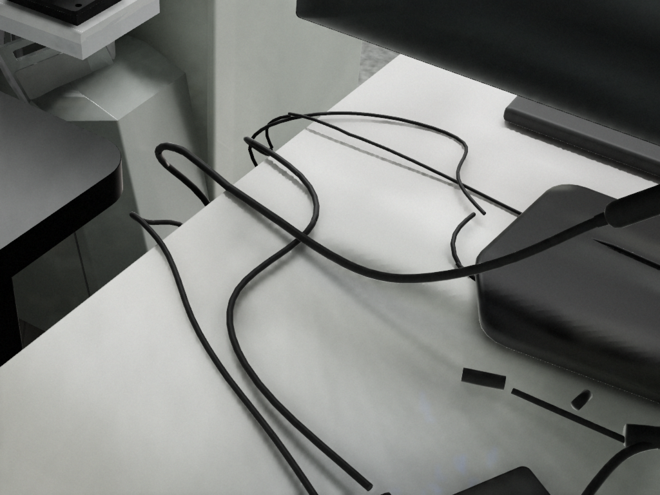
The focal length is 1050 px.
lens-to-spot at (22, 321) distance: 1345 millimetres
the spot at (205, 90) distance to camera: 1183 millimetres
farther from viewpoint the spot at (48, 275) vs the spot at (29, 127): The spot at (48, 275)
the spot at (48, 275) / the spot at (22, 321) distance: 128 millimetres
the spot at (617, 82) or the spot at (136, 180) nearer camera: The spot at (617, 82)
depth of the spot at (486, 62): 567 millimetres
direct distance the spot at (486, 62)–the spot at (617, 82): 74 millimetres
